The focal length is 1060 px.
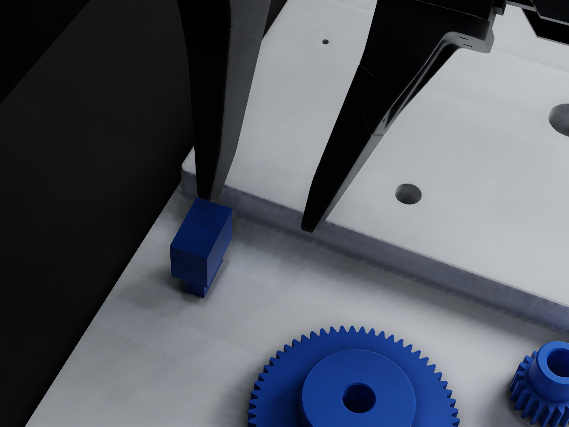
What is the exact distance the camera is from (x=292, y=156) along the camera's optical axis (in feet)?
1.199

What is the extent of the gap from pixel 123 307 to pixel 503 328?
12.3cm

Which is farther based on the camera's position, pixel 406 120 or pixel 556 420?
pixel 406 120

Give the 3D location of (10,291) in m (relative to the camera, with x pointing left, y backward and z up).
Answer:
(0.091, -0.349, -0.026)

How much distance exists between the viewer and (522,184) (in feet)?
1.190

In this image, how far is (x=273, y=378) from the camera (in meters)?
0.315

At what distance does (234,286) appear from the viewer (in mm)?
347

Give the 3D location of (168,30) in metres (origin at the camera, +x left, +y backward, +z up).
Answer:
(0.048, -0.432, 0.075)

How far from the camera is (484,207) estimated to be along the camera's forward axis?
355 mm

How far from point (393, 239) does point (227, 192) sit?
0.059 metres

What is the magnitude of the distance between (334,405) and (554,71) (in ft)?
0.564

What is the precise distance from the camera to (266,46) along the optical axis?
0.399 m

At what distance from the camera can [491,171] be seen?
0.366 metres

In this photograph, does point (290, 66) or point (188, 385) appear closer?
point (188, 385)

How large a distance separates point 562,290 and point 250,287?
0.329 ft

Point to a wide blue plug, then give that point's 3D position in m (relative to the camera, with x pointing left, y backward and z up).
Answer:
[208,237], at (0.024, -0.326, -0.007)

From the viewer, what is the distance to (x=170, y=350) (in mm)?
330

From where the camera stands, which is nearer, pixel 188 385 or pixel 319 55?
pixel 188 385
